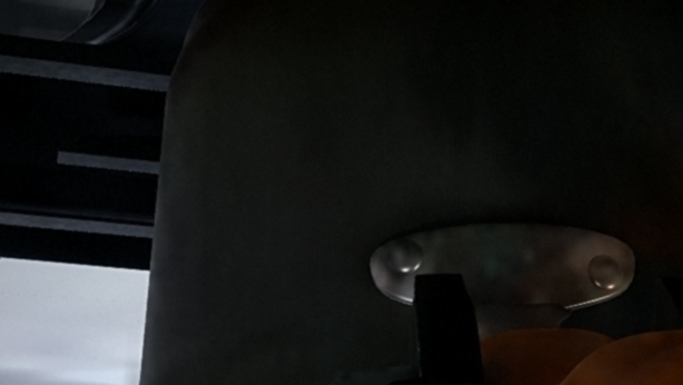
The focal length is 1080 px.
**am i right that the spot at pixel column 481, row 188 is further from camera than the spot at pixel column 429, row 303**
Yep

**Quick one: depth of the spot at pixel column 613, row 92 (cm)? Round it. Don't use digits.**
Twenty-four centimetres

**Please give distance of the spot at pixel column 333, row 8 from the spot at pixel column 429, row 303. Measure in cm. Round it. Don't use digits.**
Twelve centimetres

